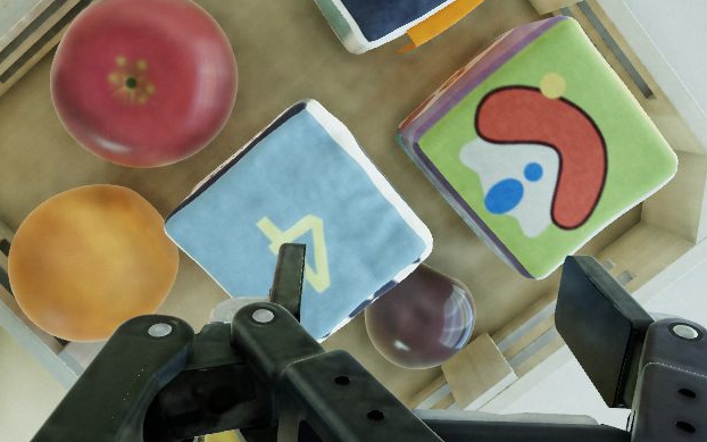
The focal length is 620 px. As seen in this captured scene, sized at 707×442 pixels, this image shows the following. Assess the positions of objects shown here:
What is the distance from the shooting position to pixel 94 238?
0.835 ft

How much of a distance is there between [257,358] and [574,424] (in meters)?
0.052

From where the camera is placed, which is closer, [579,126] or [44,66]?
[579,126]

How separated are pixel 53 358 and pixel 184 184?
0.103 m

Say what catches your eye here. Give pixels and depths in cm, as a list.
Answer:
- red apple [143,72]: 23.8 cm
- colourful cube [501,134]: 23.8 cm
- orange fruit [82,269]: 25.1 cm

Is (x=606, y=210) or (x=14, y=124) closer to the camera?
(x=606, y=210)

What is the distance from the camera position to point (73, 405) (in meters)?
0.091

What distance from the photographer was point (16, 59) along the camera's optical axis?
0.280 meters

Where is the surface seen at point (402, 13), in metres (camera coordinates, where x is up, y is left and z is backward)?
(0.077, -0.018, -0.229)

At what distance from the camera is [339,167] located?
23.7 centimetres

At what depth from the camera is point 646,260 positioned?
30.2 centimetres

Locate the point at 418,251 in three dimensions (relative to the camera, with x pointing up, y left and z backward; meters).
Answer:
(-0.012, -0.026, -0.245)

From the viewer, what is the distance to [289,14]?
30.3 cm

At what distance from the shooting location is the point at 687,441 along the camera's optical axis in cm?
8.6

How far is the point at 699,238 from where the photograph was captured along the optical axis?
0.936 ft

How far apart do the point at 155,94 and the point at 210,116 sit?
0.94 inches

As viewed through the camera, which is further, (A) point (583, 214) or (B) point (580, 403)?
(B) point (580, 403)

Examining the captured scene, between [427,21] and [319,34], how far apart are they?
0.276ft
